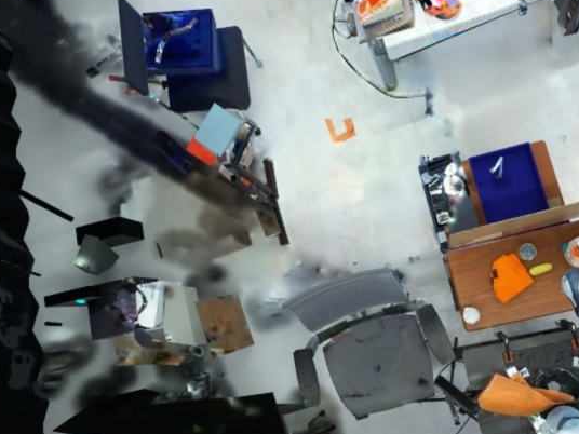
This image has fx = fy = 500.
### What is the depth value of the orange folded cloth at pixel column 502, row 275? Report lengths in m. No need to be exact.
2.1

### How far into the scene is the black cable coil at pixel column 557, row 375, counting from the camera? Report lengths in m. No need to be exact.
1.9

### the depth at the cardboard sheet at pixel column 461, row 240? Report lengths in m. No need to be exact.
2.1

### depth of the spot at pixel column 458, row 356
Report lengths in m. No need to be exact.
2.7

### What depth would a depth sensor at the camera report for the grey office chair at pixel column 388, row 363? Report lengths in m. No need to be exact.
2.4

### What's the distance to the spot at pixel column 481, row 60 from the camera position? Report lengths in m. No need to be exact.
3.0

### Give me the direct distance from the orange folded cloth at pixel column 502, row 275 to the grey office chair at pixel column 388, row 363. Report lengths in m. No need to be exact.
0.7

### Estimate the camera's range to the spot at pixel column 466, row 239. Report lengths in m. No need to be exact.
2.1

